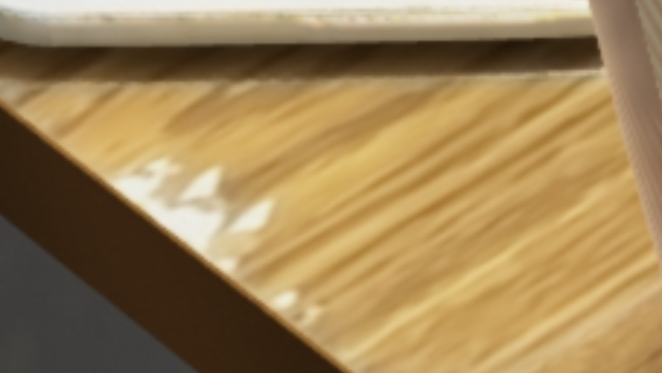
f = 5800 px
The distance of the surface at column 123, row 260 from the surface at column 10, row 354 is about 42.0 centimeters.
The camera sees the surface at column 10, row 354 at a depth of 125.5 centimeters.
In this image, the depth of the surface at column 77, row 193 is roughly 83.8 centimeters.
The surface at column 33, row 222 appears at a camera distance of 86.4 centimeters.
